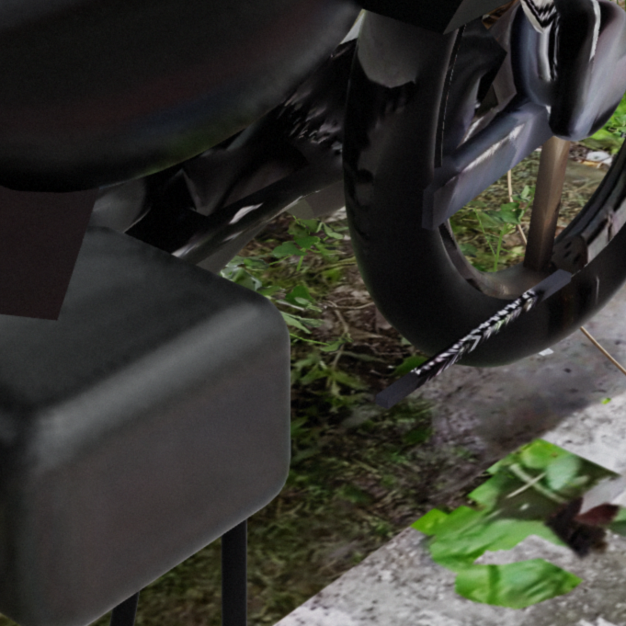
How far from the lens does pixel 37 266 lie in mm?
1226

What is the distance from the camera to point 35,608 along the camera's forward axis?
1277 mm

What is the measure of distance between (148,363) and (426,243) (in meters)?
0.391

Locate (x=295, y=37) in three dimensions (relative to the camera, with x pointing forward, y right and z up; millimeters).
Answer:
(1250, -11, 177)

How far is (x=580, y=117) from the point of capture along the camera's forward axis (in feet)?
5.678

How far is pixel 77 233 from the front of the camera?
124.4cm

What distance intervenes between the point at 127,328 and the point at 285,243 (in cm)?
88.5

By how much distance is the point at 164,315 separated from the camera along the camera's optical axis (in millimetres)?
1334

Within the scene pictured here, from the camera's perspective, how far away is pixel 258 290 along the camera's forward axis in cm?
213.6

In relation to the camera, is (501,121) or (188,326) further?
(501,121)

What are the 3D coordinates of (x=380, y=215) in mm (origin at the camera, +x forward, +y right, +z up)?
(1580, 54, 79)

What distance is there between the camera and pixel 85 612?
1.289 metres

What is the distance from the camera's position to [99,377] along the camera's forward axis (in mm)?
1268

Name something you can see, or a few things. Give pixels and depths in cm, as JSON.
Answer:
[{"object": "weeds", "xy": [281, 251], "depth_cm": 216.5}]

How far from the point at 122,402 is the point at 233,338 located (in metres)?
0.105

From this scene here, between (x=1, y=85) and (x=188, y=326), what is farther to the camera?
(x=188, y=326)

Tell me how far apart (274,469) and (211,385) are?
0.117 meters

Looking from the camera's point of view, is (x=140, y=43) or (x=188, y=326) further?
(x=188, y=326)
